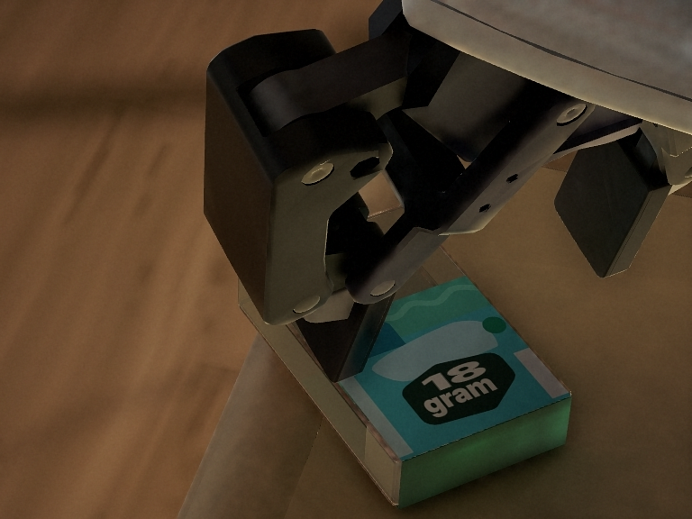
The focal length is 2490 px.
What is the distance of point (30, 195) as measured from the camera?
5.862 feet

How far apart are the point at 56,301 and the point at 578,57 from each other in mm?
1405

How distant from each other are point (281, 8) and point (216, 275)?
0.325m

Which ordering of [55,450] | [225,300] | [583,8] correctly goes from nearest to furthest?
[583,8], [55,450], [225,300]

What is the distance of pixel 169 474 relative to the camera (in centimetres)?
158.6

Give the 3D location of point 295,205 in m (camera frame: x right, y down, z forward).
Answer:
(-0.009, -0.009, 0.421)

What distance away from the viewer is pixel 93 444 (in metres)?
1.602

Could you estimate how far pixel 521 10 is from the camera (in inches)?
12.41

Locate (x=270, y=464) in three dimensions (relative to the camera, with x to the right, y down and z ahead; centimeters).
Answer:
(-1.6, 4.3, 52.2)

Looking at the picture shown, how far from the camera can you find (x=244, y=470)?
52.1 cm

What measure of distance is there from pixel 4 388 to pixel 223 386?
0.475ft

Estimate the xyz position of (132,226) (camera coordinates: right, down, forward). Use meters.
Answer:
(-0.152, -0.023, 1.767)

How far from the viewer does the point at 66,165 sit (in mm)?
1814

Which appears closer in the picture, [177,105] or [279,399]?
[279,399]

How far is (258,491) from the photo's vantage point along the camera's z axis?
0.516 meters

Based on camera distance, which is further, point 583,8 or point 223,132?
point 223,132

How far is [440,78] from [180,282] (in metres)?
1.316

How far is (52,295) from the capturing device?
170.7cm

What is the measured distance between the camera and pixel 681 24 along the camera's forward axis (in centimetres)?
31.4

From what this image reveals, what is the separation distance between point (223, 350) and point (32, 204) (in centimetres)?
20.2

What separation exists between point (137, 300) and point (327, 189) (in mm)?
1295

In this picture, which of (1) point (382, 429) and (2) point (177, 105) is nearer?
(1) point (382, 429)

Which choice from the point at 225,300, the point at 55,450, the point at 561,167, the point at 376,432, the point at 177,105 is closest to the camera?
the point at 376,432
